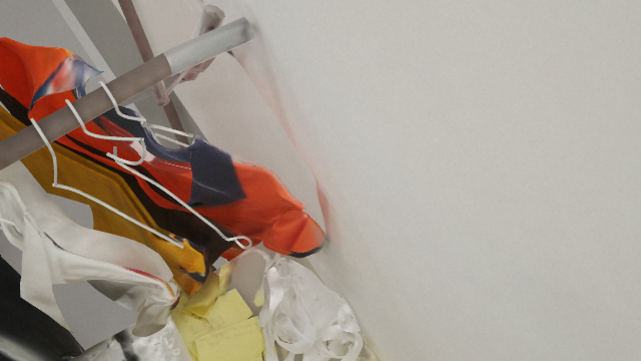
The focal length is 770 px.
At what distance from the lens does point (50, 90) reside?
998 mm

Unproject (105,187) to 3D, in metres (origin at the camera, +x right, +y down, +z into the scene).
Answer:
(-0.319, 0.010, 1.150)

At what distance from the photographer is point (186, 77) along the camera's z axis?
1036mm

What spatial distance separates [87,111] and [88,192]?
0.408 m

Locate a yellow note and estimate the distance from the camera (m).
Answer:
(231, 312), 1.294 m

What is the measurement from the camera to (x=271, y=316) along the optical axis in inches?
48.60

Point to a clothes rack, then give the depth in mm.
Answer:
(173, 73), 882 mm

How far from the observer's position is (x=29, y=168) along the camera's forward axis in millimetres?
1249

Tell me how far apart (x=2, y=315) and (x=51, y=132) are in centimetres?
37.7

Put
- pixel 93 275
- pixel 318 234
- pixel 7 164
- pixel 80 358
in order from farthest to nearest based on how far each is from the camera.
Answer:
pixel 80 358 > pixel 318 234 > pixel 93 275 > pixel 7 164

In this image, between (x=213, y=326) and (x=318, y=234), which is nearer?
(x=318, y=234)

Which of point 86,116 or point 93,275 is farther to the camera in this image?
point 93,275

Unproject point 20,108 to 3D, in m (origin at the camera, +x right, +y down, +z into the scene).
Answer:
(-0.414, -0.099, 1.067)

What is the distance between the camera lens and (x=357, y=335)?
1.265 m

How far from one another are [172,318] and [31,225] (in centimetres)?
43.4

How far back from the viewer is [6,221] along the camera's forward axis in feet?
2.972

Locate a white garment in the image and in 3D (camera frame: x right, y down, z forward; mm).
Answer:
(92, 254), at (-289, 93, 982)

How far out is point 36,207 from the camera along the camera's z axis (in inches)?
41.54

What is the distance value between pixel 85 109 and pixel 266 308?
556 millimetres

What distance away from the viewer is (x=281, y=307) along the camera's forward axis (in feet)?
4.241
